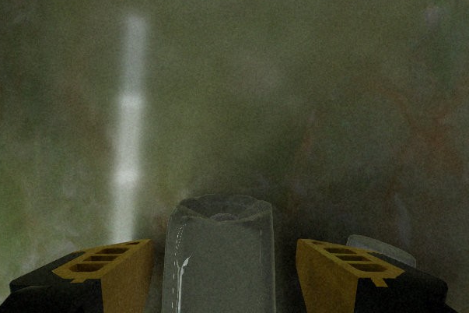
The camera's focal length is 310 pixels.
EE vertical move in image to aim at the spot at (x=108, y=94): up
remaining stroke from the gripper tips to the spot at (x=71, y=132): 1.9 inches
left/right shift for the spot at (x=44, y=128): left 4.4 inches
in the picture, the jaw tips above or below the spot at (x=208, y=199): below
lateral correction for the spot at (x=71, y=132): left 3.7 inches
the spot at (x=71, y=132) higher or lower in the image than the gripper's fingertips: higher
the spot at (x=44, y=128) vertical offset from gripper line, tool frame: up 2.0 inches
